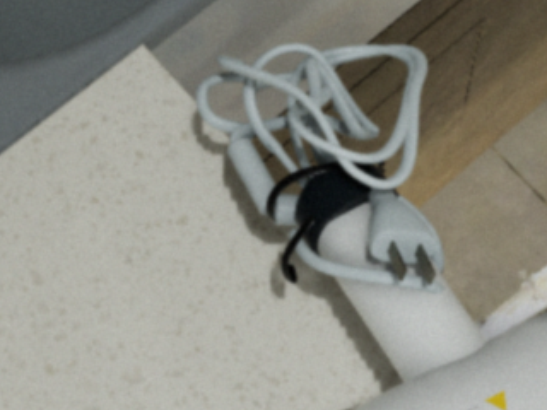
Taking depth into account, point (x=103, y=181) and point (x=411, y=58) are 18 centimeters apart.
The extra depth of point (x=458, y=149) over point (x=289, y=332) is 83 centimeters.
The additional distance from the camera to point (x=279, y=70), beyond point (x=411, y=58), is 37 centimeters.
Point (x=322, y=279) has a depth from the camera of 68 centimeters.
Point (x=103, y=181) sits 71 centimeters from the camera.
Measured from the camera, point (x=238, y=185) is 70 centimeters away.
